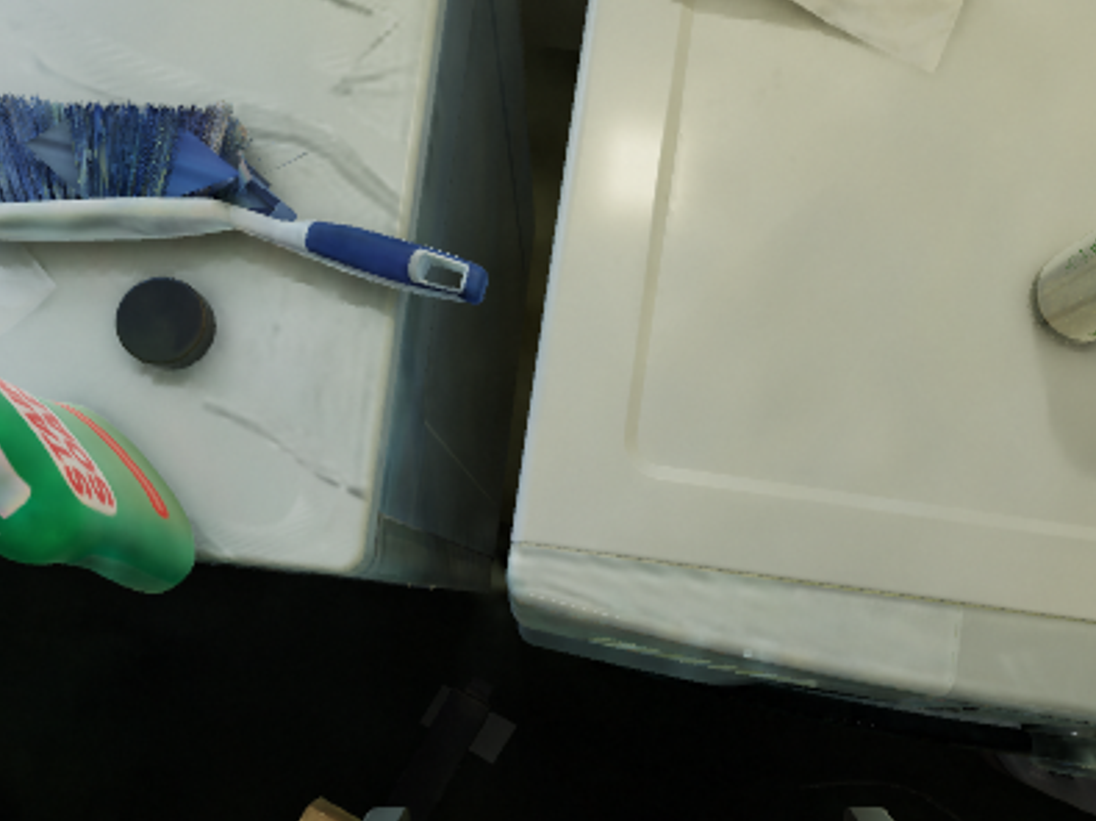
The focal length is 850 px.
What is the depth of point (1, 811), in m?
1.358
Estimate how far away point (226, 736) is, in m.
1.385
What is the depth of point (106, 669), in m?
1.382
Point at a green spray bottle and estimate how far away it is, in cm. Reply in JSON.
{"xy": [23, 461], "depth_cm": 34.8}
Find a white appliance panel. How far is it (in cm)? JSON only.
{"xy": [842, 644], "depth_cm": 41.3}
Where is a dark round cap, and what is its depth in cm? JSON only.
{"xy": [156, 331], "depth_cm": 47.6}
